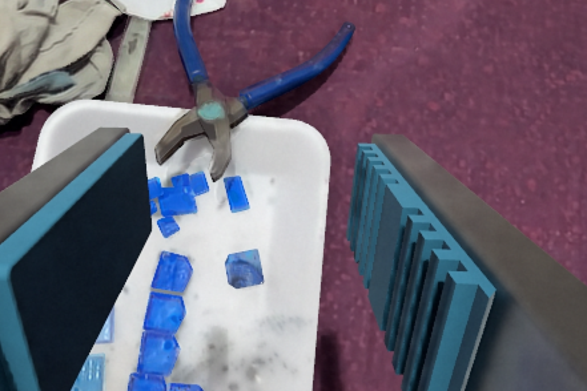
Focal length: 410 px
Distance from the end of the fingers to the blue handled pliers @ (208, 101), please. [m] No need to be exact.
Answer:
approximately 0.15 metres
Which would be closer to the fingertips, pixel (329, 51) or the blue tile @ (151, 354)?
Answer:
the blue tile @ (151, 354)
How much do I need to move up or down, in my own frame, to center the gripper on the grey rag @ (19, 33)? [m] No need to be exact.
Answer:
0.02 metres up
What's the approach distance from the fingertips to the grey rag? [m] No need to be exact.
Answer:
approximately 0.17 metres
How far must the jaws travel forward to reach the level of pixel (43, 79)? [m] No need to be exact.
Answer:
approximately 0.17 metres
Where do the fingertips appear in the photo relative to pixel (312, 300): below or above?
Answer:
above
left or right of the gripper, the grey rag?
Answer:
left
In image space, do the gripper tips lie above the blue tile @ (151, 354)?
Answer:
yes
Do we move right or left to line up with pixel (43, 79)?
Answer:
left
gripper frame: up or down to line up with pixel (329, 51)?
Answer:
up
